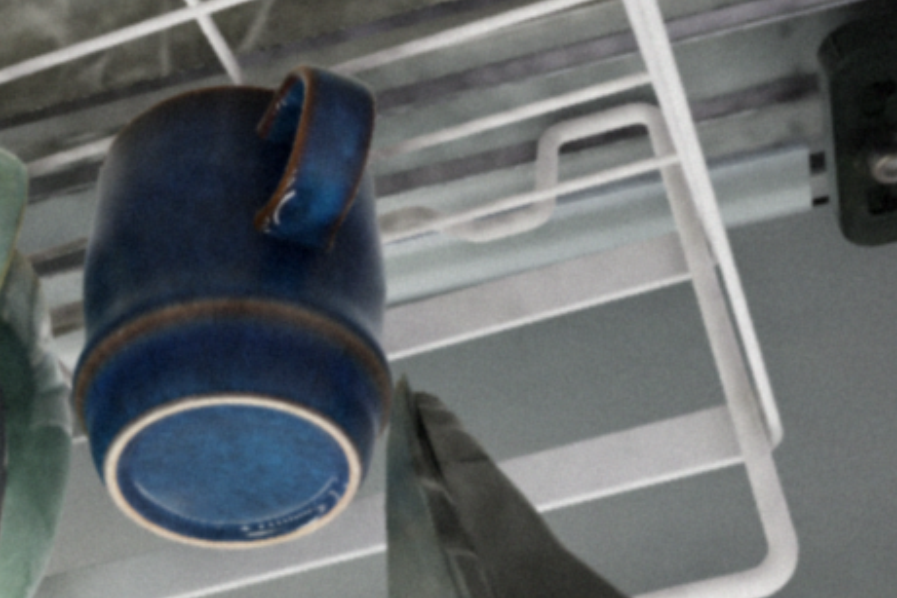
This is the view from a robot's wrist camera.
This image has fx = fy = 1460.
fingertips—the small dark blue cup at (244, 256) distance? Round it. roughly 15 cm
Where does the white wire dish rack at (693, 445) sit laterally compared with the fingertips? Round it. 10 cm to the right
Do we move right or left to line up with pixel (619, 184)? right
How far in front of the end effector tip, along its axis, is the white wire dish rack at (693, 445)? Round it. roughly 8 cm
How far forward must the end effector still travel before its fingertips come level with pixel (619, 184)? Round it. roughly 19 cm
